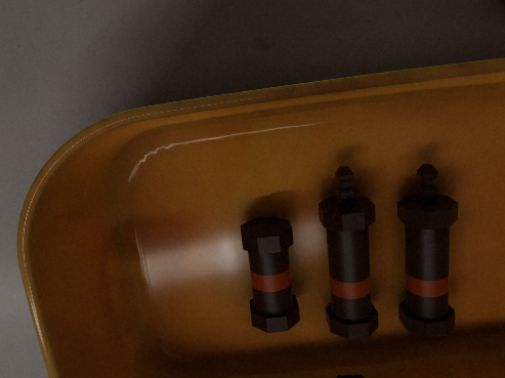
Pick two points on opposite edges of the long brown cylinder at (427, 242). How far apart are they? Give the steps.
True span ≈ 7.8 cm
Edges: (427, 164), (427, 338)
Span in pixels = 338 - 164 = 174 px
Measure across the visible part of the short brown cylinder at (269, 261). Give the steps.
True span ≈ 5.1 cm
Edges: (265, 217), (277, 331)
Span in pixels = sqrt((277 - 265)^2 + (331 - 217)^2) = 115 px
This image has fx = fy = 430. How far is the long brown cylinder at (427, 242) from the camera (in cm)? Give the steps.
Depth = focal length * true span / span in pixels = 430 * 7.8 / 174 = 19.3 cm
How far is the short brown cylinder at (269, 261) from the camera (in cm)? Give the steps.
Depth = focal length * true span / span in pixels = 430 * 5.1 / 115 = 19.1 cm
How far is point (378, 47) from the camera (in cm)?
18.1
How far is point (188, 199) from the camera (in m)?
0.20
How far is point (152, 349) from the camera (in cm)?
21.7
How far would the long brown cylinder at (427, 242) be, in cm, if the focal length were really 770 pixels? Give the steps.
Depth = focal length * true span / span in pixels = 770 * 7.8 / 174 = 34.5 cm
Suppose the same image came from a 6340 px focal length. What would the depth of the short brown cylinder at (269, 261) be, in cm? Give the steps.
Depth = focal length * true span / span in pixels = 6340 * 5.1 / 115 = 281.2 cm
